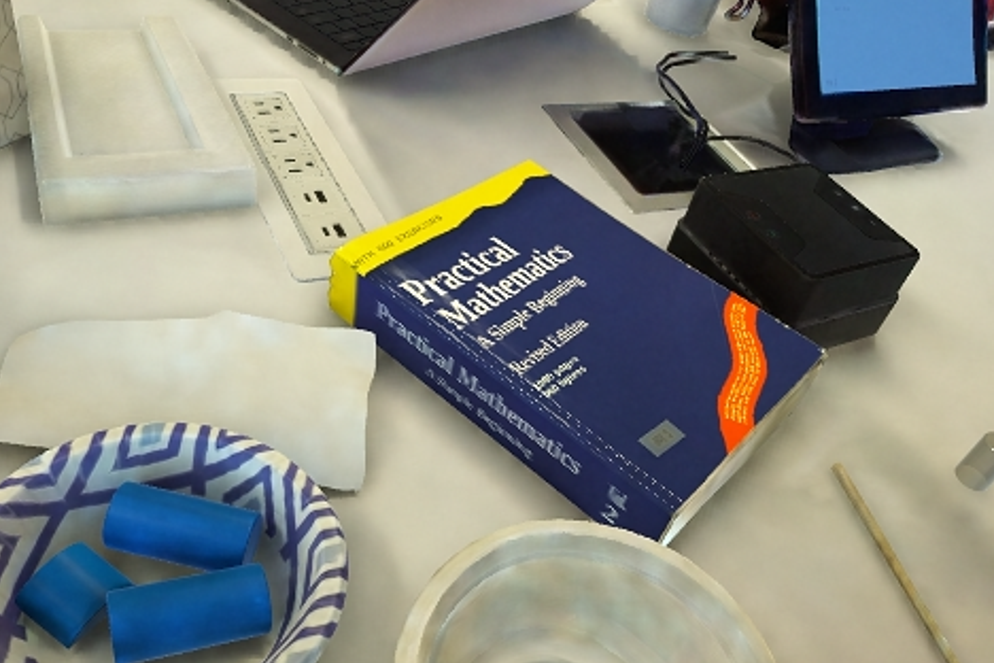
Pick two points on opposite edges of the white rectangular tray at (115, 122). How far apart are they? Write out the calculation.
Real size ≈ 12.1 cm
Opposite edges: (29, 121), (222, 103)
Size in the image = √((222 − 29)² + (121 − 103)²) = 194 px
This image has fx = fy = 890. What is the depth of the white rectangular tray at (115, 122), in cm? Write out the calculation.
Depth = focal length × real size / size in the image = 890 × 12.1 / 194 = 55.5 cm
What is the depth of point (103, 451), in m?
0.390
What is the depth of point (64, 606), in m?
0.354
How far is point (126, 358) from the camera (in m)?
0.462
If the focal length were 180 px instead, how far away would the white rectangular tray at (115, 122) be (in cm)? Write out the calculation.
Depth = focal length × real size / size in the image = 180 × 12.1 / 194 = 11.2 cm
